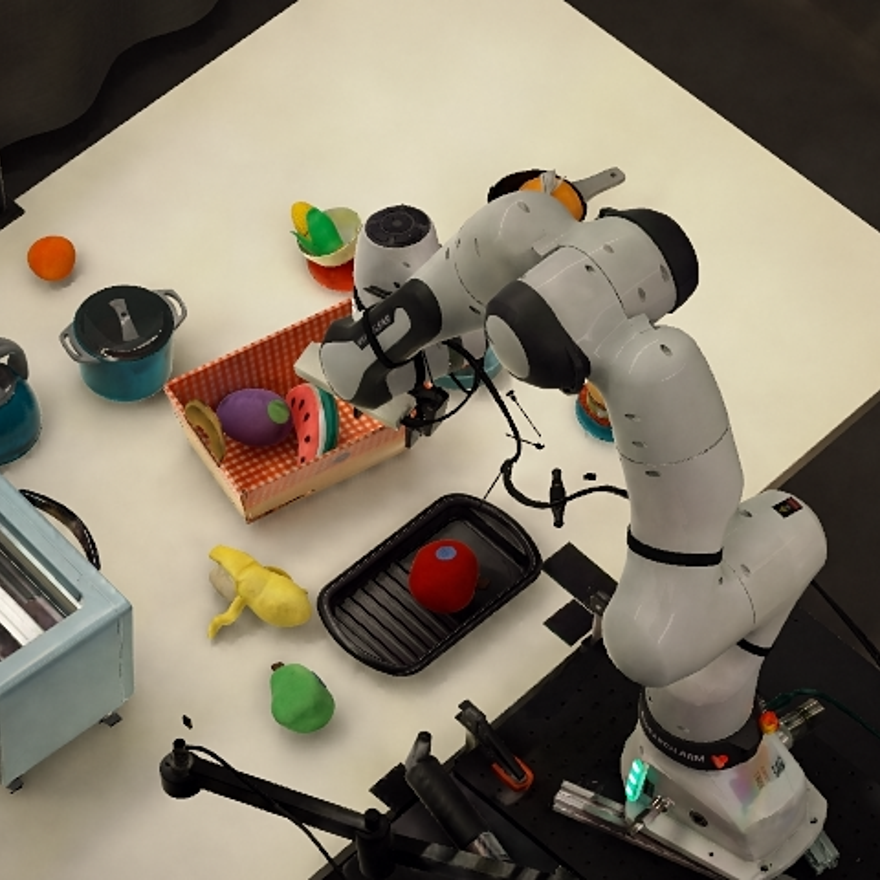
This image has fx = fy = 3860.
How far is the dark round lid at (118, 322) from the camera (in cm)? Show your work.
True size: about 11.2 cm
Edge pixels: (75, 322), (173, 322)
Apparent size = 173 - 75 = 98 px
Depth = focal length * true size / apparent size = 3860 * 11.2 / 98 = 441.1 cm
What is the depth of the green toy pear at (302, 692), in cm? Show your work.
True size: about 7.3 cm
Edge pixels: (302, 665), (302, 732)
Apparent size = 732 - 665 = 67 px
Depth = focal length * true size / apparent size = 3860 * 7.3 / 67 = 420.6 cm
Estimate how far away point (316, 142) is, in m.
4.70
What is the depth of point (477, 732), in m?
4.09
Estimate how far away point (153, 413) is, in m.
4.44
